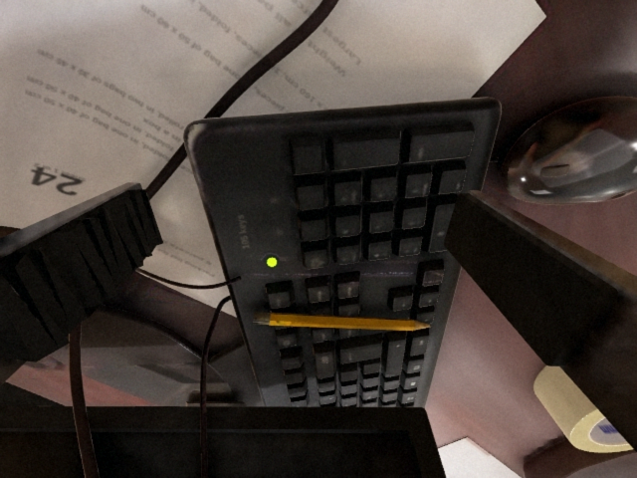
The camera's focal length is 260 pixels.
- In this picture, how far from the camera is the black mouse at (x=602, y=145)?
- 5 in
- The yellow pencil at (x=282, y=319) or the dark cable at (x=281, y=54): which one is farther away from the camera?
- The yellow pencil
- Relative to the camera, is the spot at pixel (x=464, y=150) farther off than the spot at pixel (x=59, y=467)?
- No
